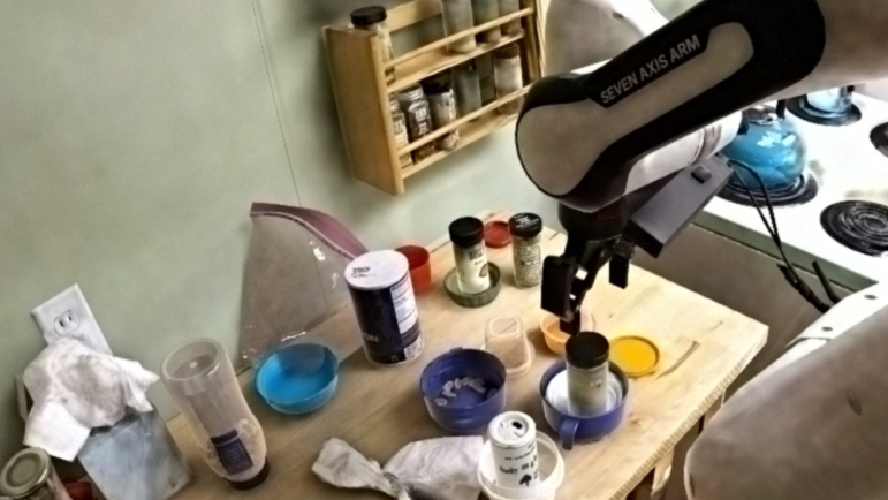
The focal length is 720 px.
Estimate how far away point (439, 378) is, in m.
0.927
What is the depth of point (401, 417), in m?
0.908
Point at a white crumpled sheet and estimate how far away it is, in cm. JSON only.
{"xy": [71, 409], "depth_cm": 73.2}
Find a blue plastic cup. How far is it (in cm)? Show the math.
Location: (461, 416)
Endpoints: (420, 388), (505, 388)
Size in pixels = 505 - 420 = 85 px
Real size ≈ 10.6 cm
Distance = focal length × real size / size in pixels = 720 × 10.6 / 85 = 89.8 cm
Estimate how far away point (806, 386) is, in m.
0.357
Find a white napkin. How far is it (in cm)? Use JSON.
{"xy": [456, 486], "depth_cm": 79.2}
